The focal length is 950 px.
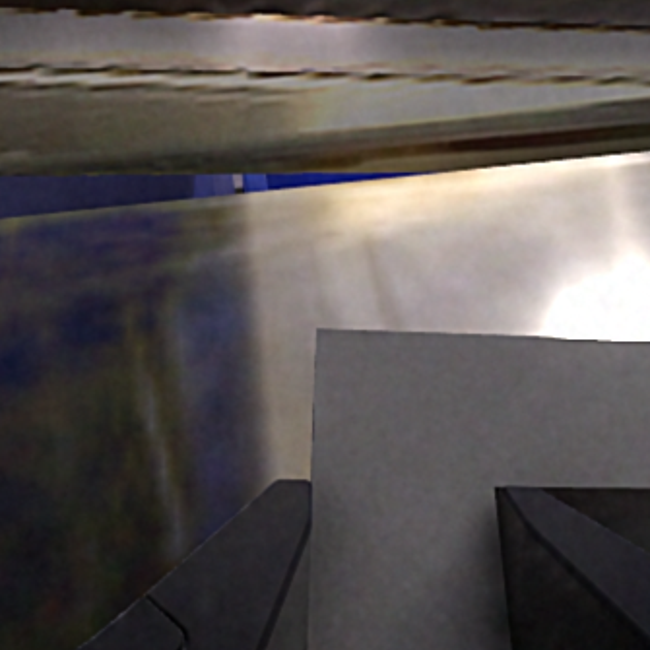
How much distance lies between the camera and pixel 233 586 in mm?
78

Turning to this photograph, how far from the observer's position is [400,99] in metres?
0.28

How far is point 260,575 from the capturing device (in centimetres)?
8.0

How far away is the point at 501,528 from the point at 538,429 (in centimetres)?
1.4

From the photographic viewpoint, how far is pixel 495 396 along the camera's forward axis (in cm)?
11.7

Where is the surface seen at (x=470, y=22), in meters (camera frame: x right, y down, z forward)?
(0.047, -0.097, 0.296)

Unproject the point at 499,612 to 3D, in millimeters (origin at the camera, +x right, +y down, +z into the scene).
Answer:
(18, 29, 102)

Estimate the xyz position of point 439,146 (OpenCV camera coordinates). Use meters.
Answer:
(0.037, -0.058, 0.303)

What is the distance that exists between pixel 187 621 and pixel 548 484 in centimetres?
5.2

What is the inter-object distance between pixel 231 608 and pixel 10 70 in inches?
8.49

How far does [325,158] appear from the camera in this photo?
11.77 inches

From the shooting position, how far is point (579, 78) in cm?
28.8

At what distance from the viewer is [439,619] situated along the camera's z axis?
101 millimetres

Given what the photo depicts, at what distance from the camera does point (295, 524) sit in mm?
93

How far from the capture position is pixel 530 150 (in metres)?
0.31
